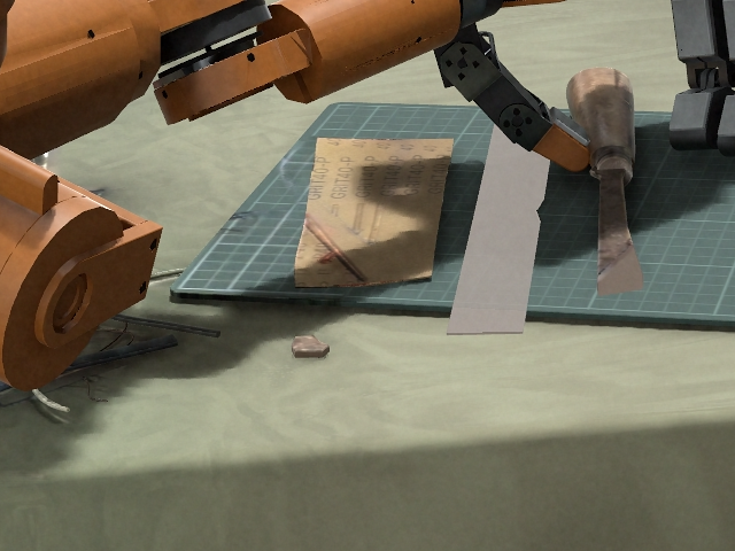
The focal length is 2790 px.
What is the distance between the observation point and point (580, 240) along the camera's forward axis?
1433 mm

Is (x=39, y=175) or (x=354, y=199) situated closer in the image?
(x=39, y=175)

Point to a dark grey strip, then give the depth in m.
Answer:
(164, 342), 1.348 m

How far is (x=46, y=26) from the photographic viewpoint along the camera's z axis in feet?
3.778

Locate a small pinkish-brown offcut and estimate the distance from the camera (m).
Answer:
(316, 347), 1.330 m

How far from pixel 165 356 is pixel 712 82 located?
1.219 ft

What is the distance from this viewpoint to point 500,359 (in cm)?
131.4

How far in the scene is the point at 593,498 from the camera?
4.121ft

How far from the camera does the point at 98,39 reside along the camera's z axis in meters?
1.175

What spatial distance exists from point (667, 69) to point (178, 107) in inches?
19.86

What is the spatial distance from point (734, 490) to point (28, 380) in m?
0.385

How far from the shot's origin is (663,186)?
1499 mm

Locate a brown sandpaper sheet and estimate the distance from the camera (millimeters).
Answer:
(355,202), 1497 millimeters

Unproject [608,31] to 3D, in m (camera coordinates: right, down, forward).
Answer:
(0.154, -0.156, 1.785)

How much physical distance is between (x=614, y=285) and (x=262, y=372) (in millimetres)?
185

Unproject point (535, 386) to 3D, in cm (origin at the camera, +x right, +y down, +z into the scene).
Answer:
(7.7, 5.1, 128.4)

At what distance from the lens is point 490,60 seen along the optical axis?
4.947ft

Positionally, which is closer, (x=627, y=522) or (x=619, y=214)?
(x=627, y=522)

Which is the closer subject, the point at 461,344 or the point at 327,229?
the point at 461,344

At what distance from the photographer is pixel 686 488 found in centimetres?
125.8
